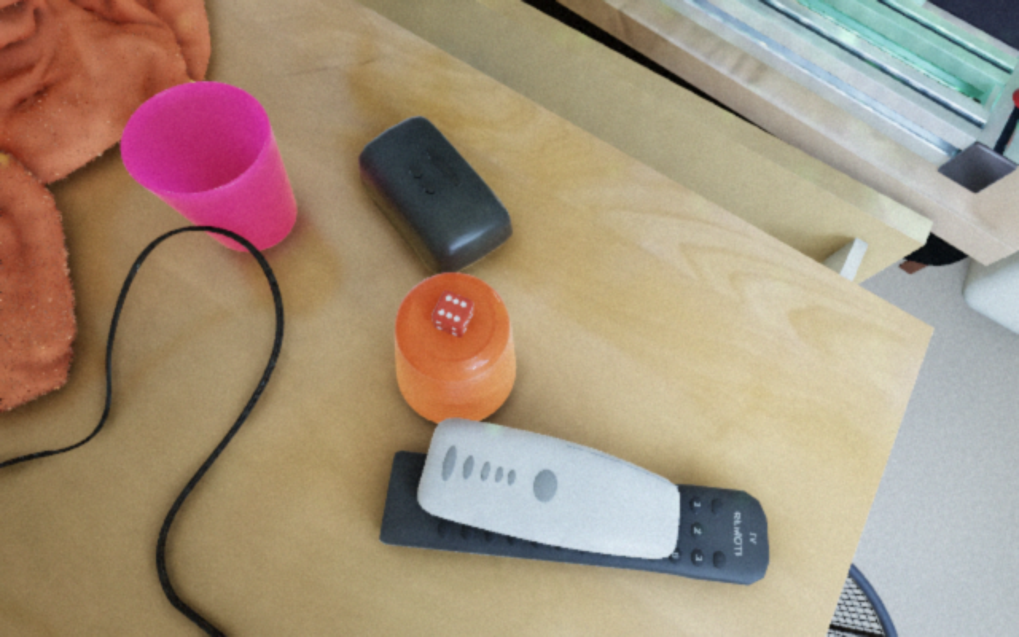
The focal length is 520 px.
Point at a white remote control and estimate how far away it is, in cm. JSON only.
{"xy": [464, 478], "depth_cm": 25.4}
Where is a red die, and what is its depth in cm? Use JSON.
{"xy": [454, 322], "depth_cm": 23.7}
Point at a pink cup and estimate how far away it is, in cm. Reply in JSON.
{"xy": [220, 179], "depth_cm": 34.7}
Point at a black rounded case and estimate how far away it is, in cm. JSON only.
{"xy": [443, 185], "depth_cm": 33.0}
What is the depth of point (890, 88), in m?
0.439
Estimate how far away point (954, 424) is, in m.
1.172
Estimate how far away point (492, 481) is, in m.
0.253
